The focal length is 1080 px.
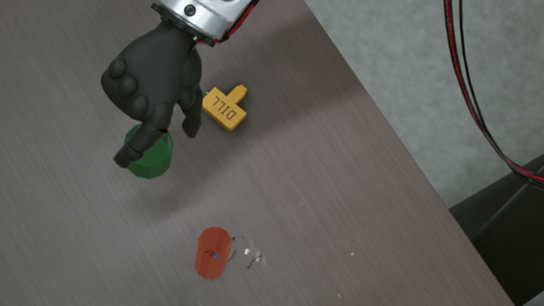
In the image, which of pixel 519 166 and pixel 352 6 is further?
pixel 352 6

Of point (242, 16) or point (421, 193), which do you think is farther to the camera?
point (421, 193)

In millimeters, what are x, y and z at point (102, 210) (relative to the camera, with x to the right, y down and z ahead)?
(-200, 68, 1278)

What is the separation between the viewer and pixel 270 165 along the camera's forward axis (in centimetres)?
132.3

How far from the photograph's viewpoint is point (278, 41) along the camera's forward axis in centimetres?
138.6

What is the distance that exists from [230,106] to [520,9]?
116.7 centimetres

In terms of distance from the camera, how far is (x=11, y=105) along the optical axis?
1.313m

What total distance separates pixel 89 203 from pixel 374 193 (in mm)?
345

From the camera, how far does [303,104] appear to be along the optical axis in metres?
1.358

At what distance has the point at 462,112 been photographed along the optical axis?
2208mm

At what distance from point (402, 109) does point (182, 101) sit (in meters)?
1.090

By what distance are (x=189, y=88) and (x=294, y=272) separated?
0.265m

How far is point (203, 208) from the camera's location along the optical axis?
129.3 cm

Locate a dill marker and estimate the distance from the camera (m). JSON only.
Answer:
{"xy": [222, 108], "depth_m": 1.332}

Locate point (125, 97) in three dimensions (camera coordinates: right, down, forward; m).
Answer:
(-0.155, -0.059, 1.145)

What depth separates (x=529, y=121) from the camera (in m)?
2.218

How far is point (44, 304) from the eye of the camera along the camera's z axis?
4.037ft

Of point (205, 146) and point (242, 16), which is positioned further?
point (205, 146)
